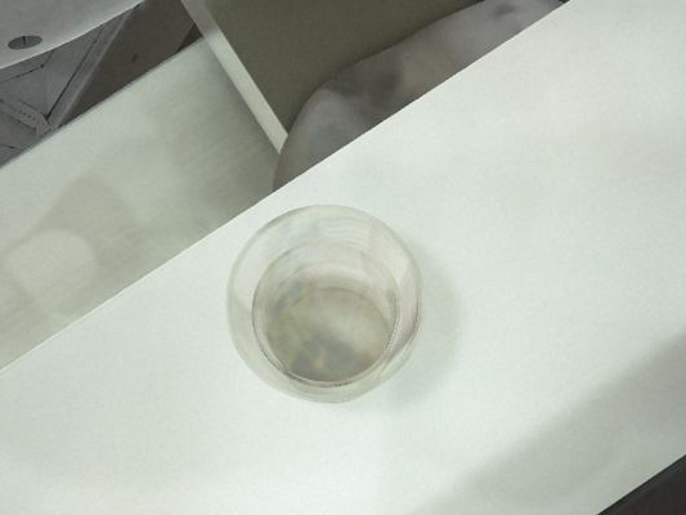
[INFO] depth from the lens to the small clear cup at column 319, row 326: 854 millimeters
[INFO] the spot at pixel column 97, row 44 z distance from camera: 1845 millimeters
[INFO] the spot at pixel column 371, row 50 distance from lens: 1105 millimeters
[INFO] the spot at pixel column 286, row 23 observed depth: 1109 millimeters
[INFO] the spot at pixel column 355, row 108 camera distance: 1082 millimeters
